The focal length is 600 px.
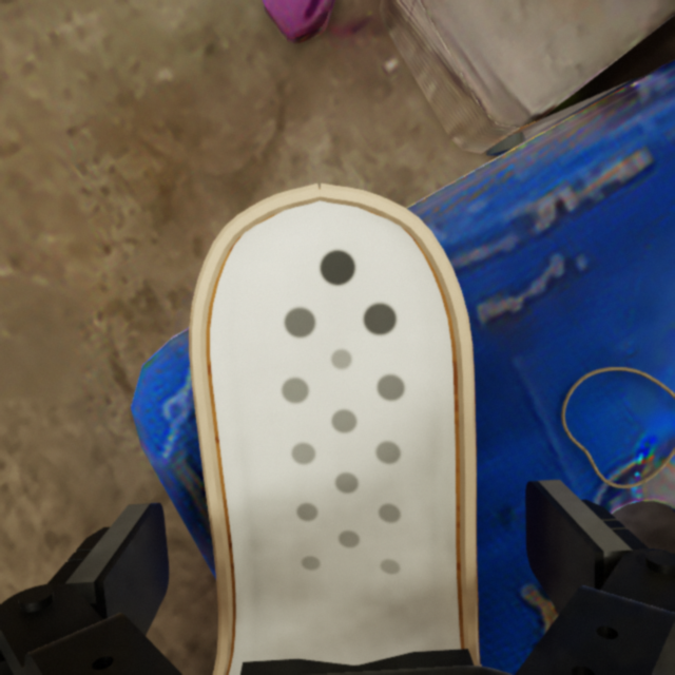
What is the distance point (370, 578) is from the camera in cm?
15.5

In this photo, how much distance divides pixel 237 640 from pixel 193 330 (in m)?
0.090

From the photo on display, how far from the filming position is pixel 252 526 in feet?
0.489

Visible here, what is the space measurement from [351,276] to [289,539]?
2.69 inches

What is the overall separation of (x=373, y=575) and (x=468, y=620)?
0.083 ft

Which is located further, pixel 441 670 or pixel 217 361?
pixel 217 361

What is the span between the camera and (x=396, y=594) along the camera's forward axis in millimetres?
157

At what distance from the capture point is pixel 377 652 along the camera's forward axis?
17.4 centimetres

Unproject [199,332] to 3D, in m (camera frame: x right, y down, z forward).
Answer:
(-0.030, -0.001, 0.130)

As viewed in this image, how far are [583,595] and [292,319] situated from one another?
0.080 metres

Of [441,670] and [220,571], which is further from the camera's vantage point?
[220,571]

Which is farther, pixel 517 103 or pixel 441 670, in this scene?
pixel 517 103

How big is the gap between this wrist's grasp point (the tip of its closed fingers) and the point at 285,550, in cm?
1.8

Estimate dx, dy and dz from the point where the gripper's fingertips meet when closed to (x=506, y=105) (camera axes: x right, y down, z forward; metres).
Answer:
(0.080, -0.157, 0.144)

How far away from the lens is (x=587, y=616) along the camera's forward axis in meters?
0.077

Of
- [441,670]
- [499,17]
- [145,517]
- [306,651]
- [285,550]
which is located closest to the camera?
[441,670]

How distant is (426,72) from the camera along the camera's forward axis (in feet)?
1.104

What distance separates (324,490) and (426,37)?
0.825ft

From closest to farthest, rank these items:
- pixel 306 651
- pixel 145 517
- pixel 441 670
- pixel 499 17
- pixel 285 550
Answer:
pixel 441 670 < pixel 145 517 < pixel 285 550 < pixel 306 651 < pixel 499 17

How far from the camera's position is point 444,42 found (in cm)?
29.0

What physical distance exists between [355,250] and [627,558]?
0.078m

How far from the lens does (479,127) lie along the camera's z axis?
1.036ft

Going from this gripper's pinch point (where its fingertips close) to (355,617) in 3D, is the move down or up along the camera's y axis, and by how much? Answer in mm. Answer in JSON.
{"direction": "down", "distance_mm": 32}

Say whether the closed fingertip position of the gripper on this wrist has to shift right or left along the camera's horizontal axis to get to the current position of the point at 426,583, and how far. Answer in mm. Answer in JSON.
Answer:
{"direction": "right", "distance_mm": 20}

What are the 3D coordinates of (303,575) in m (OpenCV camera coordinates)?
(-0.009, 0.062, 0.158)

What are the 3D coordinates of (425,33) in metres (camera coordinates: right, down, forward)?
(0.044, -0.153, 0.304)

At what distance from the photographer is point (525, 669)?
0.068 m
